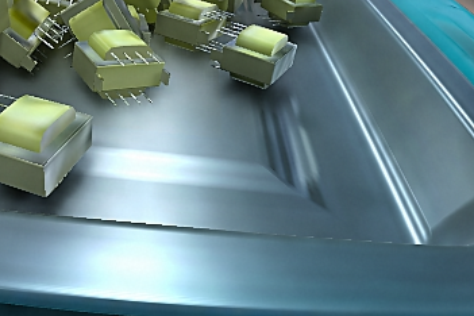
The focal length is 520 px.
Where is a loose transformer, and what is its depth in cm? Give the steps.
Location: (295, 11)
Opposite edges: (260, 6), (322, 6)
Size in the image = 322 − 260 = 62 px
Physical size ≈ 2.2 cm
Depth = focal length × physical size ÷ size in the image = 520 × 2.2 ÷ 62 = 18.5 cm
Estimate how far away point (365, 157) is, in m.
0.122
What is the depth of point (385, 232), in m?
0.101
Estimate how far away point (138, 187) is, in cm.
9.5
